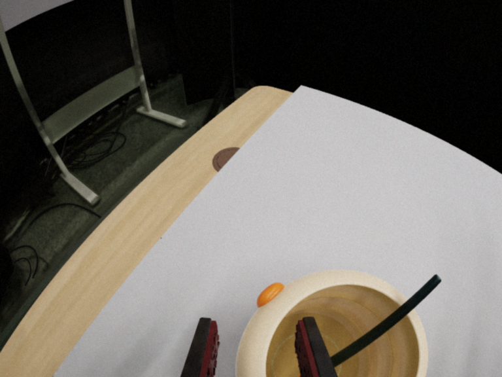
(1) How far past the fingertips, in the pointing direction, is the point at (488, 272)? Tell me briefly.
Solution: Estimated 8.2 cm.
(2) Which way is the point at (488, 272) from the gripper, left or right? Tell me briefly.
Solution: I'm going with right.
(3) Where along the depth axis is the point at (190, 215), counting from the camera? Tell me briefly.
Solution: Its depth is about 25.3 cm.
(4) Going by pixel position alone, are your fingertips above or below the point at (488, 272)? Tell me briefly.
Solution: In the picture, the fingertips are below the point at (488, 272).
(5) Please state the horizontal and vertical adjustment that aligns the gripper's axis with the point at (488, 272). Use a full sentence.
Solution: It's 29.6 cm right and 5.3 cm down in the gripper's frame.
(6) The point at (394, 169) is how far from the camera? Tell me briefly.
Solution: Roughly 30.2 cm.
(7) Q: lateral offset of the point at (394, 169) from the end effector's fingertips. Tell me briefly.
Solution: 20.0 cm right, more or less.
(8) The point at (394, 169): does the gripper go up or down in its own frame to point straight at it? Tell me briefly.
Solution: You'd move up.
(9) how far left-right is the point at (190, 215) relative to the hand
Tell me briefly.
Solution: Close to 6.7 cm left.
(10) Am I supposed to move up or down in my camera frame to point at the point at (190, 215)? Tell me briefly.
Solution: Needs to go up.
